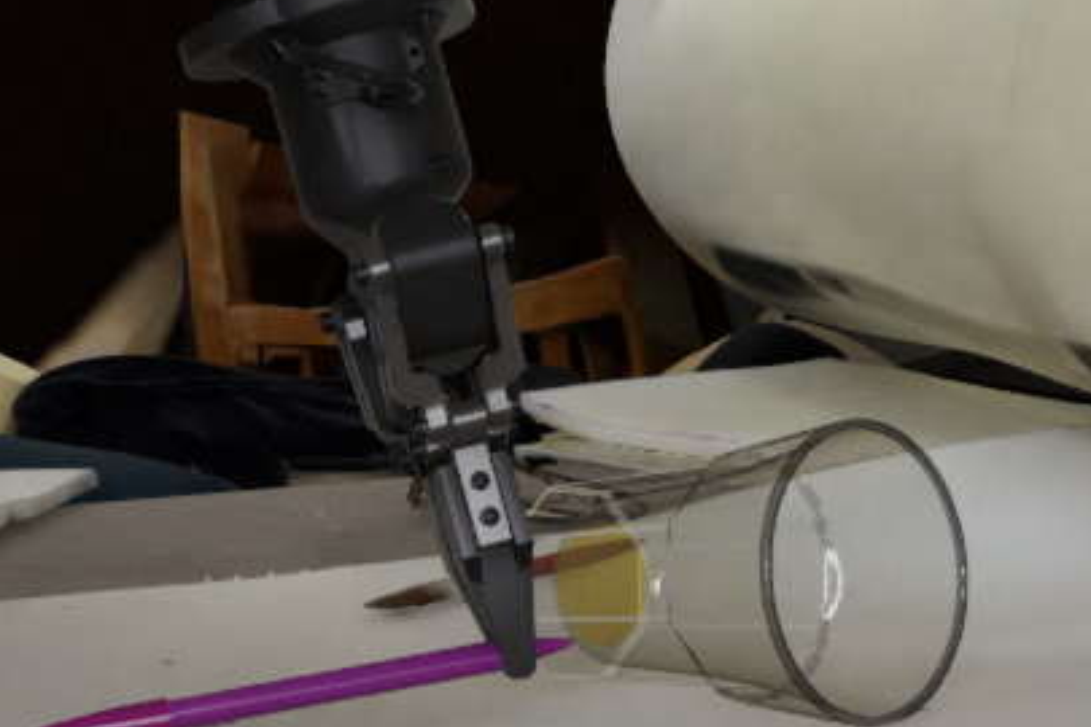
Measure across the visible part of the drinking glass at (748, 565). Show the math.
Physical span: about 7.5 cm
Edge pixels: (742, 447), (757, 707)
Span in pixels = sqrt((757 - 742)^2 + (707 - 447)^2) = 260 px
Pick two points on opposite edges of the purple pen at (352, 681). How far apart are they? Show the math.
Physical span: about 9.1 cm
Edge pixels: (170, 716), (501, 654)
Span in pixels = sqrt((501 - 170)^2 + (716 - 654)^2) = 337 px
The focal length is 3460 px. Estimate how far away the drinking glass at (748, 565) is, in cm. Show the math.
Depth = focal length * physical span / span in pixels = 3460 * 7.5 / 260 = 99.8 cm
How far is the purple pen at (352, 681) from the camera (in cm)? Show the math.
Depth = focal length * physical span / span in pixels = 3460 * 9.1 / 337 = 93.4 cm
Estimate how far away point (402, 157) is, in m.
0.938
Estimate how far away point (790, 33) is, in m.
1.650
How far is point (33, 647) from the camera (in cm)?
118.6
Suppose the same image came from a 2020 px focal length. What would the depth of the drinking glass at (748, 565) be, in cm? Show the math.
Depth = focal length * physical span / span in pixels = 2020 * 7.5 / 260 = 58.3 cm
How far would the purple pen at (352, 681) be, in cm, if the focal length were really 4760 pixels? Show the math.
Depth = focal length * physical span / span in pixels = 4760 * 9.1 / 337 = 128.5 cm
